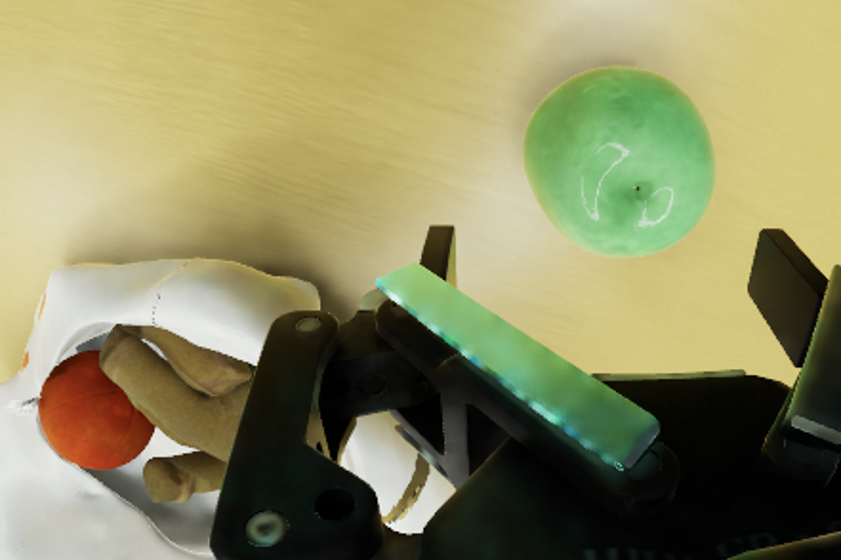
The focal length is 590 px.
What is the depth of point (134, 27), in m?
0.248
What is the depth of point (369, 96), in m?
0.270
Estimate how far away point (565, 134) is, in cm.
21.6
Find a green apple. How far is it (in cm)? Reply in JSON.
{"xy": [643, 157], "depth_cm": 20.5}
